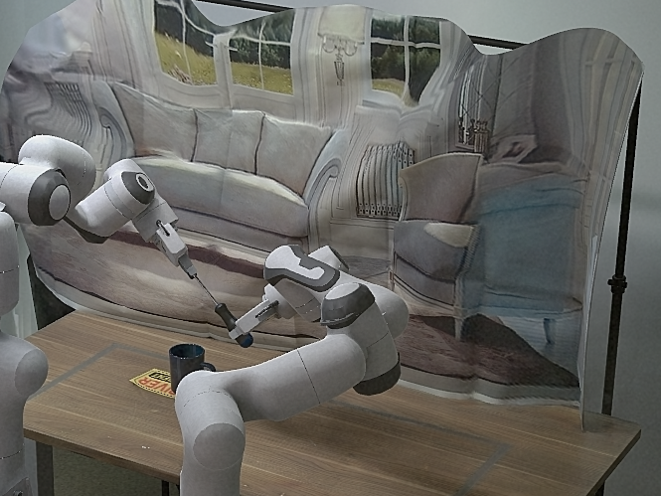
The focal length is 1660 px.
In the real scene, the yellow bumper sticker located at (x=157, y=385) and point (x=635, y=94) are separated by 4.3 ft, point to point.
The camera depth at the yellow bumper sticker located at (x=157, y=385) is 12.8 ft.
Seen from the camera, point (x=57, y=325) lies at a depth of 13.8 ft.
The real-world distance between point (x=483, y=426) and point (x=456, y=477) is approximately 0.8 ft.
In the real scene, point (x=178, y=139) and point (x=57, y=325) are separated by 1.9 ft, point to point.
Point (x=178, y=139) appears at a camera distance of 13.3 ft.
Between point (x=38, y=113) and point (x=610, y=467), the nearer to the camera turns out to be point (x=610, y=467).
Point (x=483, y=426) is at a depth of 12.3 ft.
